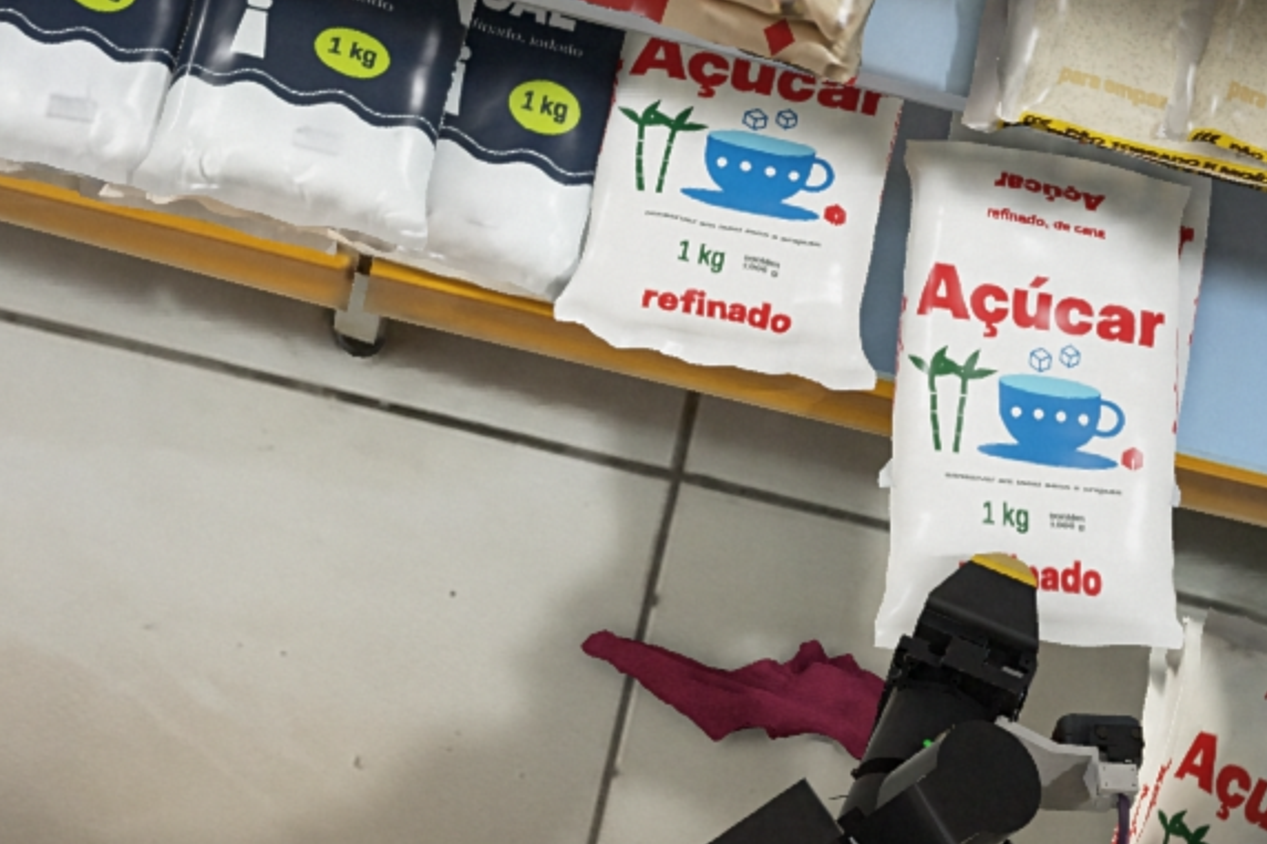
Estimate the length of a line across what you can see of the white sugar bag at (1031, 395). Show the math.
Real size ≈ 14.6 cm
Edges: (894, 394), (1177, 398)
Apparent size = √((1177 - 894)² + (398 - 394)²) = 283 px
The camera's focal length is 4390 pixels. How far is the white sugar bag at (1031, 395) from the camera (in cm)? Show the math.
Depth = focal length · real size / apparent size = 4390 · 14.6 / 283 = 226.5 cm
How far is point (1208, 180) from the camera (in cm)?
231.2
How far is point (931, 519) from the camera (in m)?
2.241
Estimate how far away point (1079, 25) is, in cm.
202.1
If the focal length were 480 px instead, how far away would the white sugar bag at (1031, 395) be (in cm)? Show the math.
Depth = focal length · real size / apparent size = 480 · 14.6 / 283 = 24.8 cm
